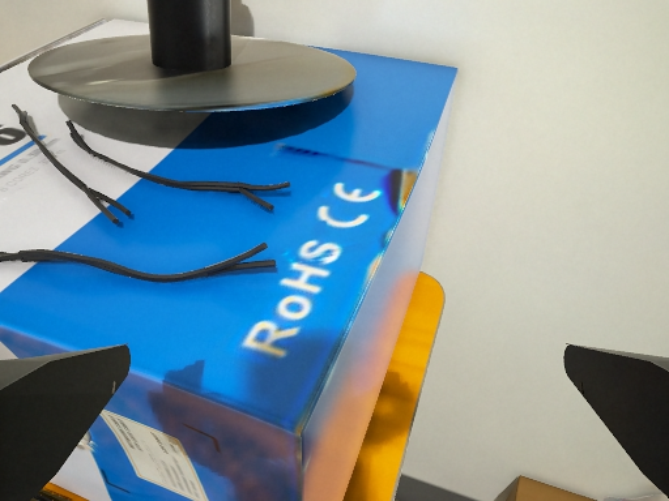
How far is the dark grey disc at (153, 63) away from the dark grey strand at (122, 208)? I need it in inches.
Roughly 5.5 inches
How far is point (241, 345) away from point (166, 159)? I need it in inches.
Roughly 6.7 inches
How far is point (367, 346) away from point (175, 60)? I need it in inches.
Roughly 9.4 inches
How far is point (221, 34) away from point (259, 497)? I need it in inches.
Roughly 11.9 inches
How much distance separates the camera from point (367, 346)? I need it in inches.
Roughly 12.0 inches
Out of the dark grey strand at (122, 208) and point (175, 60), which is closer in?
The dark grey strand at (122, 208)
If you measured from the camera, how much farther would point (259, 497) be than point (128, 354)? I need it in inches.
Roughly 5.8 inches
So how far away from us is the dark grey disc at (153, 63) in this picture? I need it in inches.
Roughly 14.7 inches
